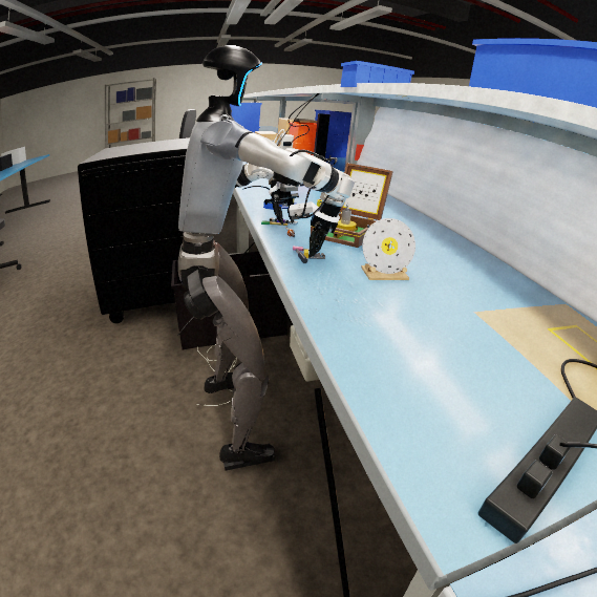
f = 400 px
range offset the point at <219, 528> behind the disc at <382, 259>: 207 millimetres
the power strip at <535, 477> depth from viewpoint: 350 millimetres
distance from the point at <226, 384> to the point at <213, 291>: 731 millimetres
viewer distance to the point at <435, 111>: 1435 millimetres
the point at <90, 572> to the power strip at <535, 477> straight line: 1293 millimetres
